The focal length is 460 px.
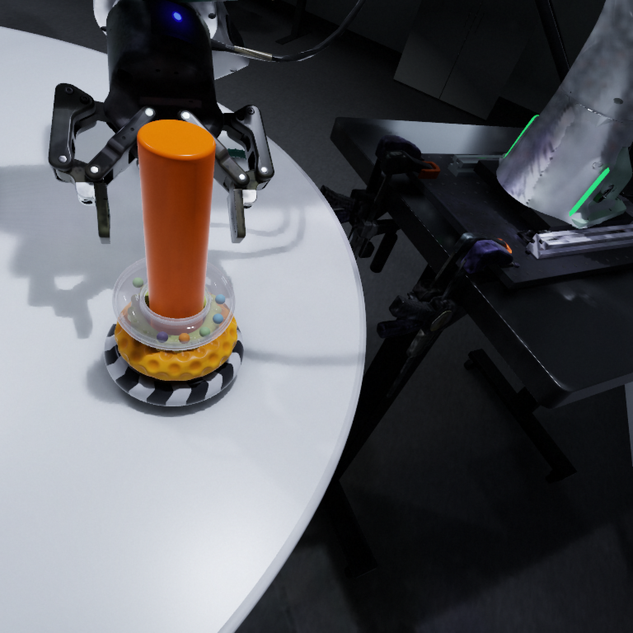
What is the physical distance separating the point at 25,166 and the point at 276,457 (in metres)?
0.412

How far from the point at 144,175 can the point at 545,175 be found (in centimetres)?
57.8

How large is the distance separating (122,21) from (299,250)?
0.263 m

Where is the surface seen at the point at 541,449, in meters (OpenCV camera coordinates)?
(0.819, 0.484, 1.688)

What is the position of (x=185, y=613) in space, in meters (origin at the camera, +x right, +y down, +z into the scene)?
(-0.075, 0.171, 0.268)

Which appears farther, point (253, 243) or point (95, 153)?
point (95, 153)

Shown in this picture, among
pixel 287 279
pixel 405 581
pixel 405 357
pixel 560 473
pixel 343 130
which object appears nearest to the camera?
pixel 287 279

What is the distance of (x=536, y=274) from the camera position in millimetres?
619

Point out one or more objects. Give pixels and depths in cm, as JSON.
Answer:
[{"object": "orange rod", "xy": [166, 205], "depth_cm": 25.4}, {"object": "clear ring", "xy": [130, 303], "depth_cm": 30.6}]

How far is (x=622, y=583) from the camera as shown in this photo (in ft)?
4.980

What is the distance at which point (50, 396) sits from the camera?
333mm

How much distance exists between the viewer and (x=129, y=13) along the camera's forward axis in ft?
1.033

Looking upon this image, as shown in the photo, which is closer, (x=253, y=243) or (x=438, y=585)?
(x=253, y=243)

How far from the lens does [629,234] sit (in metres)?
0.714

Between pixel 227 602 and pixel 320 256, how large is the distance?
34.4 cm

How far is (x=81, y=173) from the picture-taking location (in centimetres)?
31.4

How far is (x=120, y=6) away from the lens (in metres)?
0.319

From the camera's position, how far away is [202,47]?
0.336m
